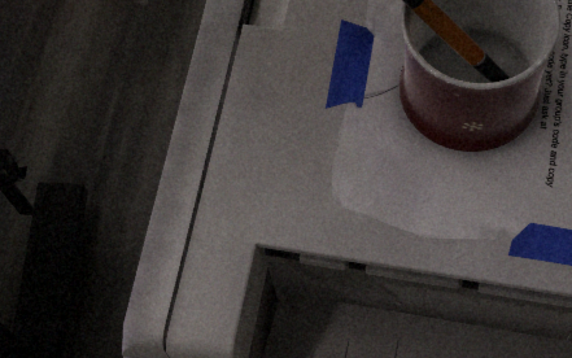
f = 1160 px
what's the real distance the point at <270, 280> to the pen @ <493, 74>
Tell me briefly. Around 21.8 centimetres, point to point.
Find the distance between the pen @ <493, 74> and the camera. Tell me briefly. Close to 71.2 centimetres.
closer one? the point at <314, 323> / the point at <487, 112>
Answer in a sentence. The nearer one is the point at <487, 112>.
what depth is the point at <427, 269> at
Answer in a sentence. I'd estimate 71.5 centimetres.
